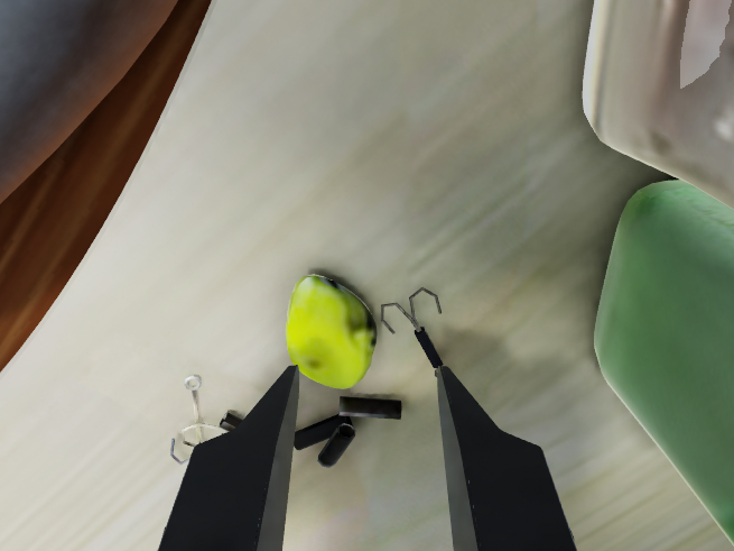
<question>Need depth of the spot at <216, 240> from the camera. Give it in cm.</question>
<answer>Its depth is about 16 centimetres.</answer>
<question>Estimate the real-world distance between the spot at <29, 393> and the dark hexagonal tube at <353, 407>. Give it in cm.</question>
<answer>Somewhere around 9 centimetres.</answer>
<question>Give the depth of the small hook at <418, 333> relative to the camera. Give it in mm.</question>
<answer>169 millimetres from the camera.</answer>
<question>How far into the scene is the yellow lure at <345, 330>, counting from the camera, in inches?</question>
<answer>Around 6 inches.</answer>
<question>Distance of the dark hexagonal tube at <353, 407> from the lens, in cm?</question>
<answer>It's about 18 centimetres away.</answer>
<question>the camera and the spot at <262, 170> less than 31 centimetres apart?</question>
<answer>yes</answer>
